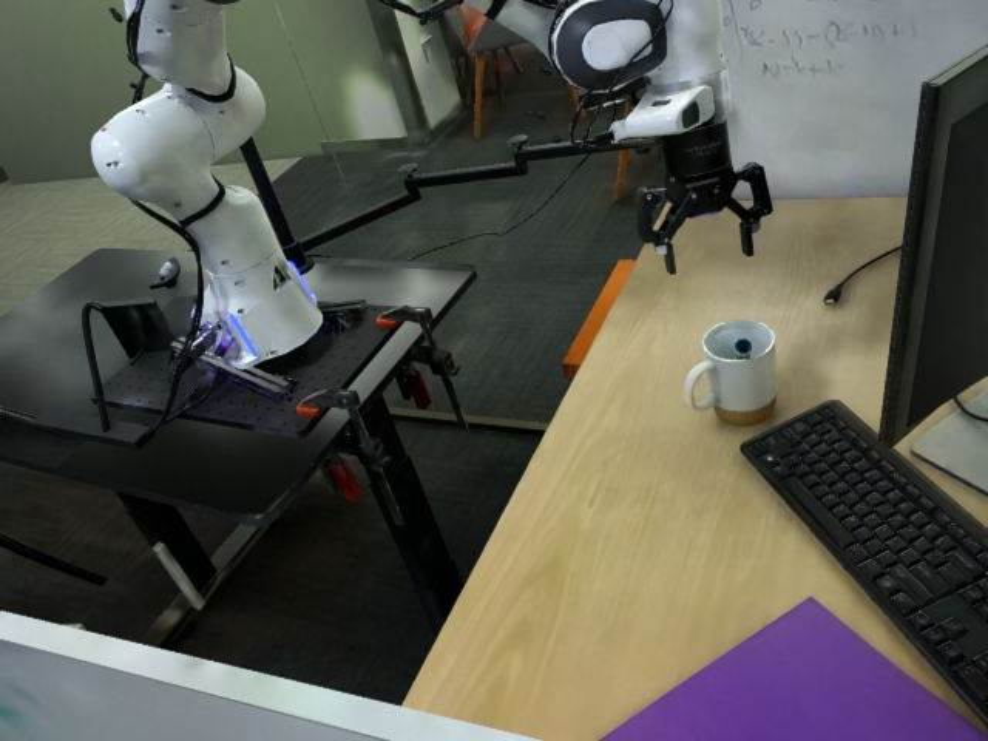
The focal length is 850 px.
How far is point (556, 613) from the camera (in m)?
0.941
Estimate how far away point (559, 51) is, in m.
0.877
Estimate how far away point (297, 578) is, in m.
2.171
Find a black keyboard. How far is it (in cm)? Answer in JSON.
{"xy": [937, 612], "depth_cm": 81.5}
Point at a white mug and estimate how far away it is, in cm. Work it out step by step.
Location: (735, 385)
Edge pixels: (719, 419), (759, 322)
Size in pixels = sqrt((759 - 719)**2 + (419 - 322)**2) = 105 px
Actual size ~ 13.5 cm
Depth = focal length * actual size / size in pixels = 850 * 13.5 / 105 = 109.3 cm
